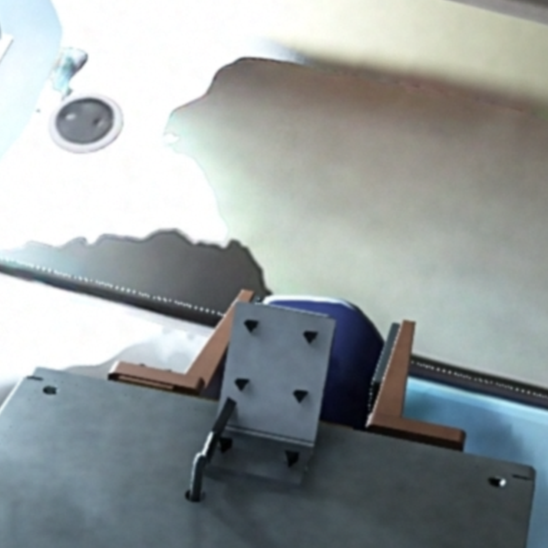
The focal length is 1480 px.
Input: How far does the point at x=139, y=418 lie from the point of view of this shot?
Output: 399 mm
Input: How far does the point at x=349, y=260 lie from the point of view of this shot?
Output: 536 mm
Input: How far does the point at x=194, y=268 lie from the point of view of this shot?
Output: 536 mm
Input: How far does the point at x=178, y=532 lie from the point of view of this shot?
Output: 360 mm
